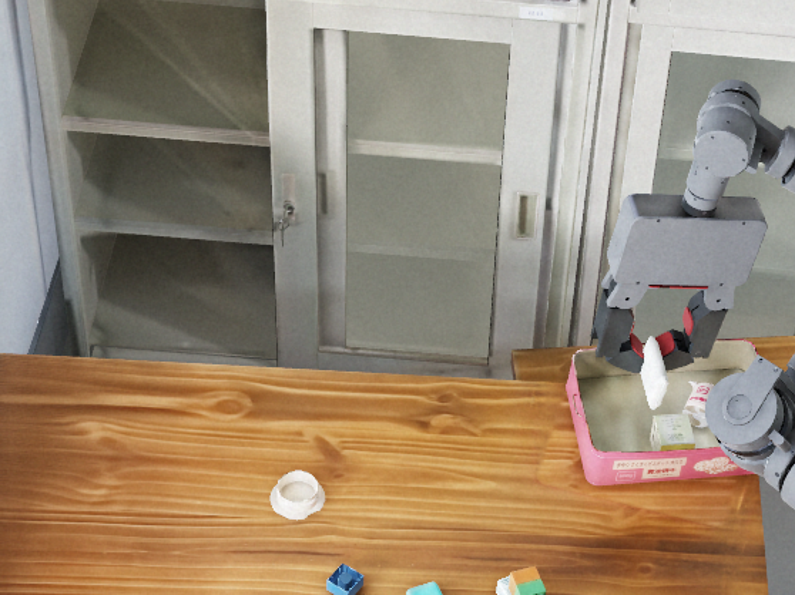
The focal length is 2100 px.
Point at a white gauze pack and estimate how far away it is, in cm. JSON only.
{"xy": [656, 379], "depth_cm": 265.9}
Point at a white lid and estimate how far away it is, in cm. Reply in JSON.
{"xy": [291, 503], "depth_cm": 257.2}
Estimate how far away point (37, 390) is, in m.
2.700
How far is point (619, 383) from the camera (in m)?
2.778
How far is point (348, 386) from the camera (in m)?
2.744
